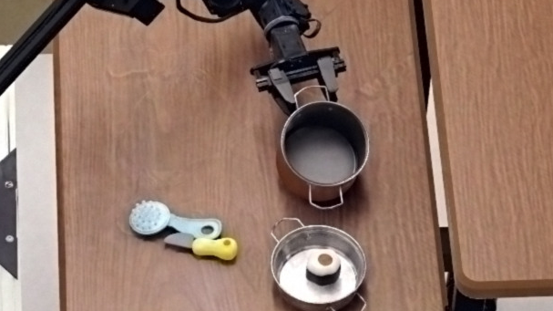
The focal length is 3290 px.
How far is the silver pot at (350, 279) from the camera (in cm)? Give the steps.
Real span: about 10.0 cm
Edge pixels: (271, 268), (366, 268)
Apparent span = 366 - 271 = 95 px
Depth = focal length * real span / apparent span = 3290 * 10.0 / 95 = 346.3 cm
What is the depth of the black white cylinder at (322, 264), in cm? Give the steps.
Real span: about 4.0 cm
Edge pixels: (322, 249), (322, 286)
Apparent span = 286 - 249 = 37 px
Depth = focal length * real span / apparent span = 3290 * 4.0 / 37 = 355.7 cm
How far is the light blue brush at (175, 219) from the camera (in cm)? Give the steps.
Real span: about 9.9 cm
Edge pixels: (129, 216), (221, 223)
Apparent span = sqrt((221 - 129)^2 + (223 - 216)^2) = 92 px
Depth = focal length * real span / apparent span = 3290 * 9.9 / 92 = 354.0 cm
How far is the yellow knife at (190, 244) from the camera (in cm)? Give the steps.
Real span: about 8.0 cm
Edge pixels: (163, 241), (236, 250)
Apparent span = sqrt((236 - 163)^2 + (250 - 241)^2) = 74 px
Depth = focal length * real span / apparent span = 3290 * 8.0 / 74 = 355.7 cm
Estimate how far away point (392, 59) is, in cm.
369.7
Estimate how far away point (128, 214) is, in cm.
356.1
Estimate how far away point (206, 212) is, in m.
3.565
